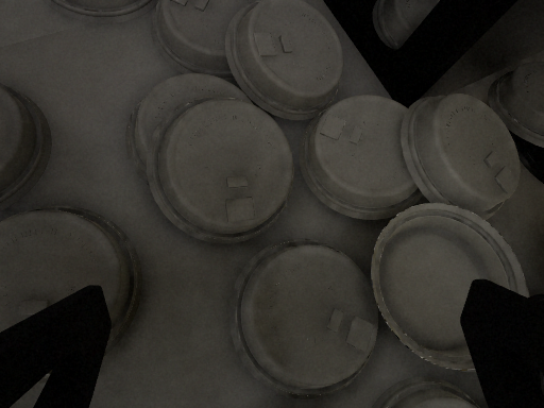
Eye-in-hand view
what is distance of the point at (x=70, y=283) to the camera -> 173 mm
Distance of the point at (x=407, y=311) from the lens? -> 204 mm
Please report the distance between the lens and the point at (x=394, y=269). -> 211 mm
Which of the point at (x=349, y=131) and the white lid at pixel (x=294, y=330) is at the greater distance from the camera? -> The point at (x=349, y=131)
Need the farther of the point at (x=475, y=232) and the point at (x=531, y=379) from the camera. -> The point at (x=475, y=232)
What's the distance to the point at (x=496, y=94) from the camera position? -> 288 mm
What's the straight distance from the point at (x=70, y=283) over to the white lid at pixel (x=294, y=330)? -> 107 mm
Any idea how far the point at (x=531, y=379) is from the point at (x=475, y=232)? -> 150 mm
